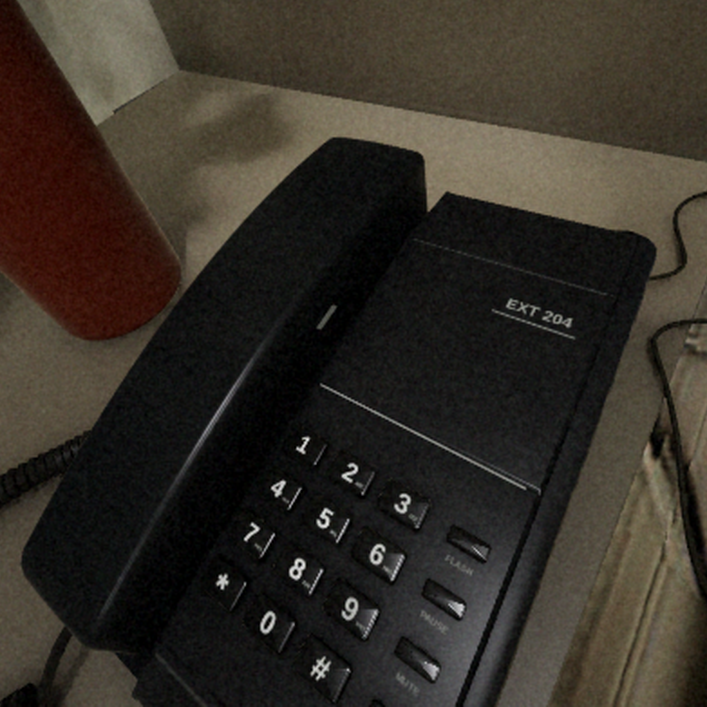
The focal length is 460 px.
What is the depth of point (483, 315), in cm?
14.6
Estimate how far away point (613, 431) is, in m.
0.166
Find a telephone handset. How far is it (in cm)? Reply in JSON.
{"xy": [292, 272], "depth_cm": 14.6}
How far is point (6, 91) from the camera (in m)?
0.155
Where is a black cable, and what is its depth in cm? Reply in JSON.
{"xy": [657, 358], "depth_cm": 17.4}
